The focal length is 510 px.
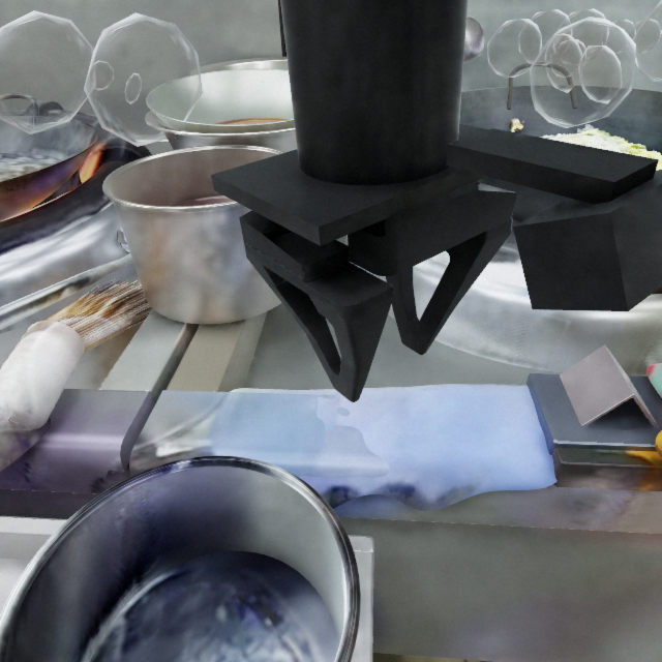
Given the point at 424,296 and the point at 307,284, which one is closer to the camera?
the point at 307,284

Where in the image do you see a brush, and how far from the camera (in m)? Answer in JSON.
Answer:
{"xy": [40, 389], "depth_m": 0.396}

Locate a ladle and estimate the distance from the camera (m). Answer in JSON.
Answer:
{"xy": [7, 313], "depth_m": 0.519}

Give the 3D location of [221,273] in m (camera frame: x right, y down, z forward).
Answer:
(-0.105, -0.055, 0.490)

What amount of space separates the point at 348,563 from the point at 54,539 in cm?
14.9

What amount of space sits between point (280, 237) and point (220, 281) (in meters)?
0.32

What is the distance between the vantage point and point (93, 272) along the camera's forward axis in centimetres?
61.0

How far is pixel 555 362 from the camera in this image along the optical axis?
532mm

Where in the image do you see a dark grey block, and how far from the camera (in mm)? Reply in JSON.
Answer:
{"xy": [585, 439], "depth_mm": 356}

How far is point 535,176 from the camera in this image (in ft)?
0.41

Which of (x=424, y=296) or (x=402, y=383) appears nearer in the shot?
(x=402, y=383)

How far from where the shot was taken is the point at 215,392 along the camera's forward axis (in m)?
0.44

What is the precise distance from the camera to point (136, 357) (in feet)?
1.60

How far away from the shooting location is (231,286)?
50.1cm

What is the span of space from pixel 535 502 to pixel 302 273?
0.29m

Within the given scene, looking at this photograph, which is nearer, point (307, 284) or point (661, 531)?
point (307, 284)

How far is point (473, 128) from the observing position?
0.20 m

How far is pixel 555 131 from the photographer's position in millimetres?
762

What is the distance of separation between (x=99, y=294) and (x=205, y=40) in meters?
0.70

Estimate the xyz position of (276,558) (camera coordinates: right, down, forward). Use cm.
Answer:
(-3.6, 14.9, 33.3)
